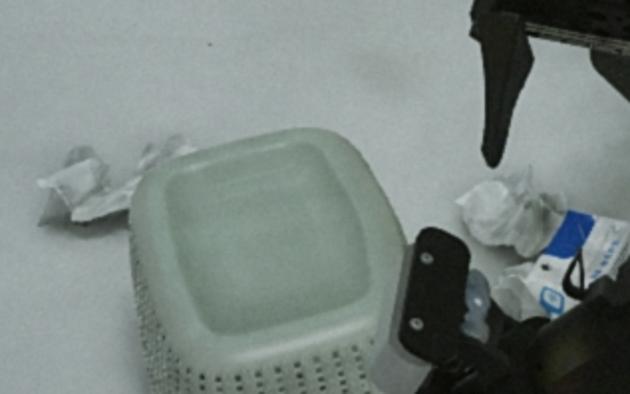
<question>Checking: how far is the green basket seen at (313, 273) from my camera right now (feet)? Leave out the unit.</question>
<answer>5.0</answer>
<question>How far away does point (440, 30) sit from the point where this was shot (feet)? Leave out the unit.</question>
<answer>6.2</answer>
<question>Find the distance between the crumpled white tissue seen at (88, 203) and the camera. I need it in feet. Leave out the unit.</question>
<answer>5.7</answer>
<question>How far is the crumpled white tissue seen at (88, 203) to the green basket seen at (313, 273) (feet)? Leave out the unit.</question>
<answer>0.8</answer>
